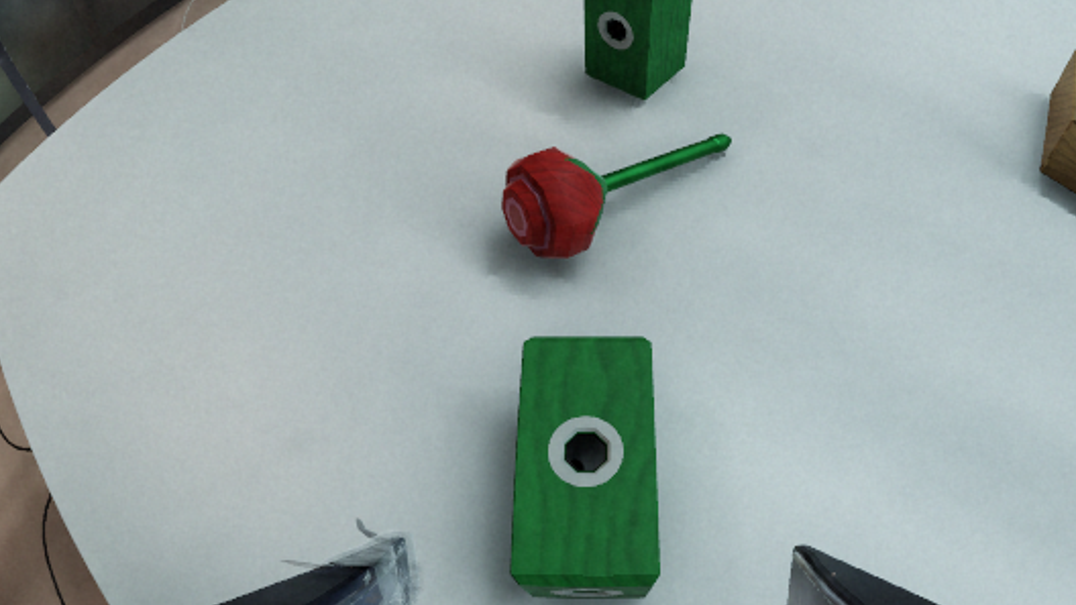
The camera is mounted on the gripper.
Let's figure out how wide the green block at column 565, row 548 is. Answer in a sentence. -> The real-world width of the green block at column 565, row 548 is close to 2.8 cm.
Which sits further from the lens, the rose or the green block at column 565, row 548? Answer in a sentence. -> When the green block at column 565, row 548 and the rose are compared by camera distance, the farther is the rose.
